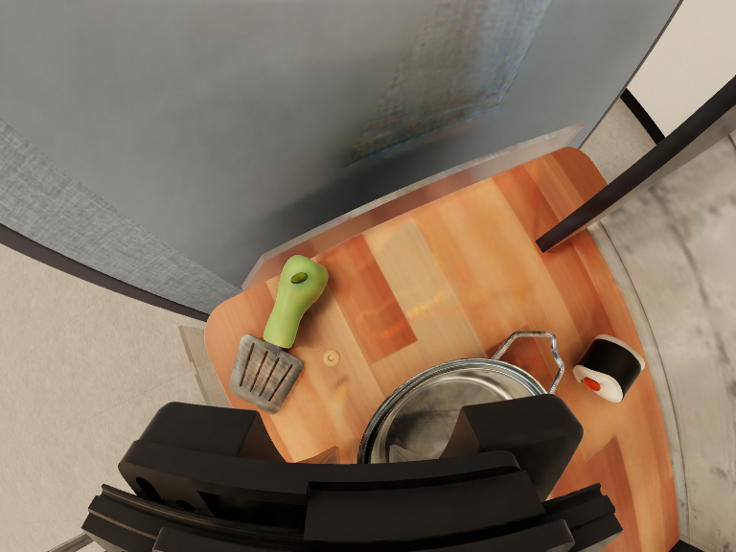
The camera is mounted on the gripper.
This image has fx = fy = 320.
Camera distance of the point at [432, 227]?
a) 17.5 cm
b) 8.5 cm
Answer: a)
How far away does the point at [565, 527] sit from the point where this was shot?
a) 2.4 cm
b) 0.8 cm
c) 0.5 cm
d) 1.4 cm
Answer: a)
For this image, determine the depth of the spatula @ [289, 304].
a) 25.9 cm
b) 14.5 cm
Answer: b)
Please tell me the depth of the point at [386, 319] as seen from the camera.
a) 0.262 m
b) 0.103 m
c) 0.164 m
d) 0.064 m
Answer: c)
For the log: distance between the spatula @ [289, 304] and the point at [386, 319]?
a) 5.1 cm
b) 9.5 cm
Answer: a)
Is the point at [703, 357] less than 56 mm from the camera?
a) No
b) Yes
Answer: a)
